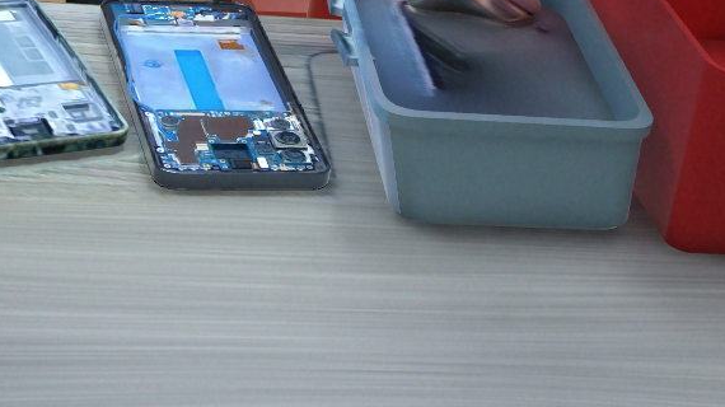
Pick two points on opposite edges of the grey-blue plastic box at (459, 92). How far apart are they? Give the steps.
Physical span: about 12.1 cm
Endpoints: (356, 85), (648, 107)
Apparent span = sqrt((648 - 356)^2 + (107 - 85)^2) = 293 px
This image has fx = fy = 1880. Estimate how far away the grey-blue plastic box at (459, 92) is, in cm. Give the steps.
Depth = focal length * physical span / apparent span = 1880 * 12.1 / 293 = 77.6 cm
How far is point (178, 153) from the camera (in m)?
0.77
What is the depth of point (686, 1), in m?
0.95
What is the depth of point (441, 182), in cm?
75.3
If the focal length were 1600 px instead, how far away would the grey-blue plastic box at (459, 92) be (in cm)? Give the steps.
Depth = focal length * physical span / apparent span = 1600 * 12.1 / 293 = 66.1 cm
